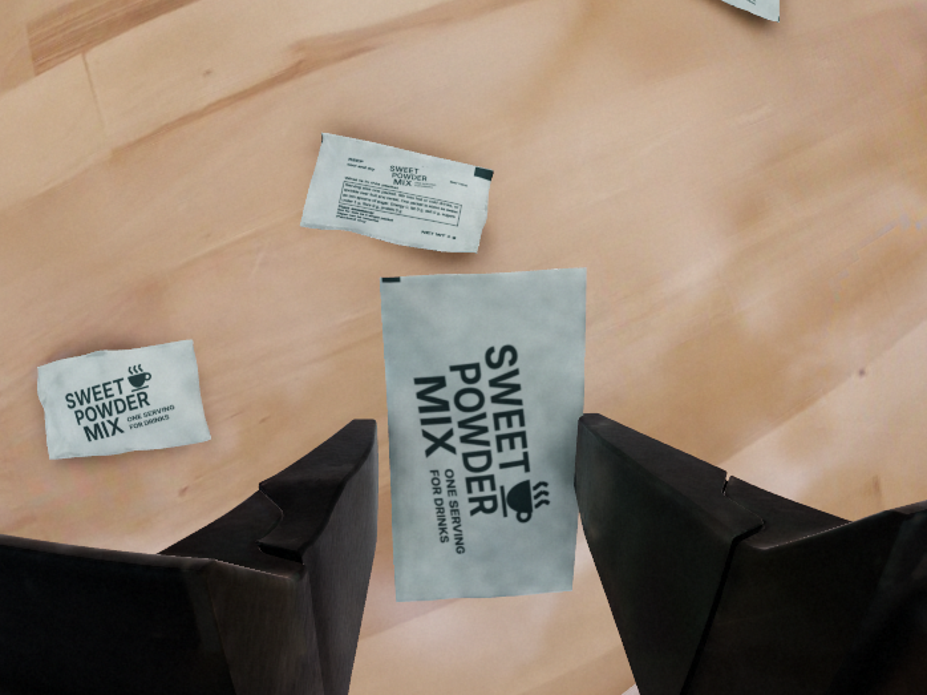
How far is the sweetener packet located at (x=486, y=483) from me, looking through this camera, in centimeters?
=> Around 10.4 cm.
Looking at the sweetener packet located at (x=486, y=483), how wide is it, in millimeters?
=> Around 32 mm.
